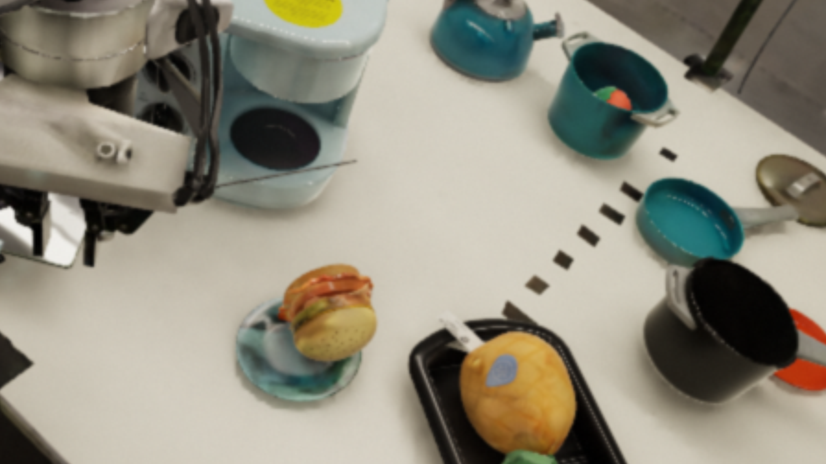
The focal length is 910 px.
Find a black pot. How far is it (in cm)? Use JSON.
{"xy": [703, 337], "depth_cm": 76.8}
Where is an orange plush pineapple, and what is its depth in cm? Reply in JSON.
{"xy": [506, 371], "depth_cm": 70.7}
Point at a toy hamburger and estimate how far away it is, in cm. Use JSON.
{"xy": [316, 308], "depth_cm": 71.1}
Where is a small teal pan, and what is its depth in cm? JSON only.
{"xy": [710, 227], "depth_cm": 98.4}
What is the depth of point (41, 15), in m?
0.44
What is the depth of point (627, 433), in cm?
78.9
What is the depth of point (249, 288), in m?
0.79
